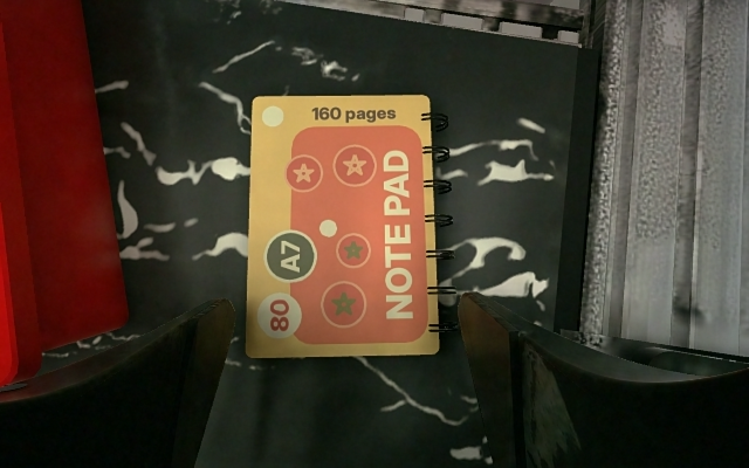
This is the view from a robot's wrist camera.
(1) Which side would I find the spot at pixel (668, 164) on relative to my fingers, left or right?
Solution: right
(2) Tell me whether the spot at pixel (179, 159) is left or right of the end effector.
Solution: left
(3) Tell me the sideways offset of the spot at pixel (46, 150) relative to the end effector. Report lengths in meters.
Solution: 0.10 to the left
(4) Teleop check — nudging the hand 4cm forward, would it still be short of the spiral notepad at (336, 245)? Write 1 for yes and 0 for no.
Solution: 0
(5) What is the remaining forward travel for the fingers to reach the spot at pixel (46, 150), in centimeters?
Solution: 3
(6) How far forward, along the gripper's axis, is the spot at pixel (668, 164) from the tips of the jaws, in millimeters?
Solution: 61
